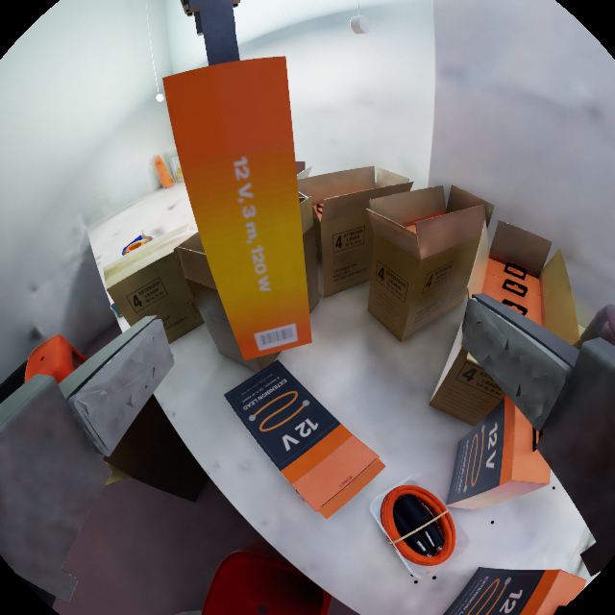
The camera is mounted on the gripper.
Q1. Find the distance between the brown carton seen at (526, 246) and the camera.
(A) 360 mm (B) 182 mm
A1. A

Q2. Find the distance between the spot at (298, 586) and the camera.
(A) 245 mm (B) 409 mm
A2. B

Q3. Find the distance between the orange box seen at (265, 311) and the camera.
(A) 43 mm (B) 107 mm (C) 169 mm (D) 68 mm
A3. C

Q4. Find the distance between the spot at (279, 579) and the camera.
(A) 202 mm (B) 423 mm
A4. B

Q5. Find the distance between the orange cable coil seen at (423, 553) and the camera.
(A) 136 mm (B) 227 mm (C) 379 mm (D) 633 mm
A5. B

